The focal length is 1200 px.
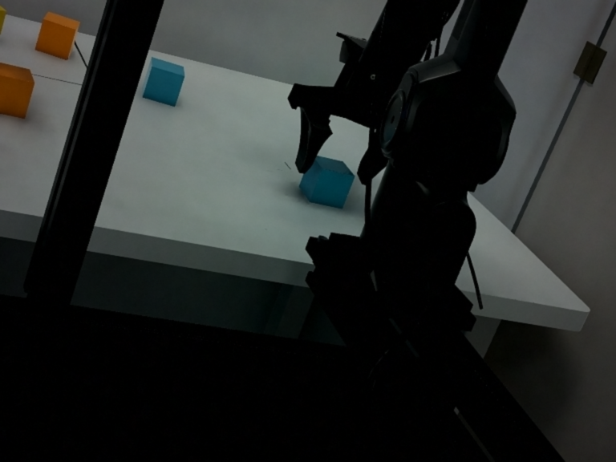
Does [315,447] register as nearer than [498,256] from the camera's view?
Yes

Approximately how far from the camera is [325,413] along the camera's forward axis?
86.5cm

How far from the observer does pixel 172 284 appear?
1.812 meters

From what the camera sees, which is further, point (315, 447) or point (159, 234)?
point (159, 234)

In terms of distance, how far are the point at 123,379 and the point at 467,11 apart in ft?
1.347

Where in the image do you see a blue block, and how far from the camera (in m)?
[330, 174], 1.272 m

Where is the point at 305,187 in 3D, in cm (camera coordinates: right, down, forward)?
(-0.3, -4.7, 129.7)

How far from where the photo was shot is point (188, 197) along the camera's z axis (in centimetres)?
117.0

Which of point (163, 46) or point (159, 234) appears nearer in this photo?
point (159, 234)

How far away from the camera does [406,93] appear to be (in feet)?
3.219

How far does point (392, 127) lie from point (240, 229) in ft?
0.713

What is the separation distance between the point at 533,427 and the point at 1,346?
39.8 cm

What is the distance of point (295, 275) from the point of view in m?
1.126

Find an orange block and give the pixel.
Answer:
(57,41)

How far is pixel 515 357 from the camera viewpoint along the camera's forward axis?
1412 millimetres

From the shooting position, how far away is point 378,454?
839 mm

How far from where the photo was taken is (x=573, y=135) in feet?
4.506

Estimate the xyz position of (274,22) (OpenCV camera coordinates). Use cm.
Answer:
(-4.6, -28.9, 165.1)

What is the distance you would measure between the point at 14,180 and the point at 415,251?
0.364 meters
